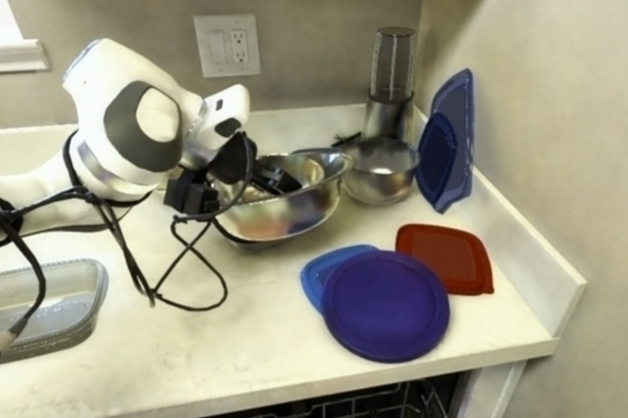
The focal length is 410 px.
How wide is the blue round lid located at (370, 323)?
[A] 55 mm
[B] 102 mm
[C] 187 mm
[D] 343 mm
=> C
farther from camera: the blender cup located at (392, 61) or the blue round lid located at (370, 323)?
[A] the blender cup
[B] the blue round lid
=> A
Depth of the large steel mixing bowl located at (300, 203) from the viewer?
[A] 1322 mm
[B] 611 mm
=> B
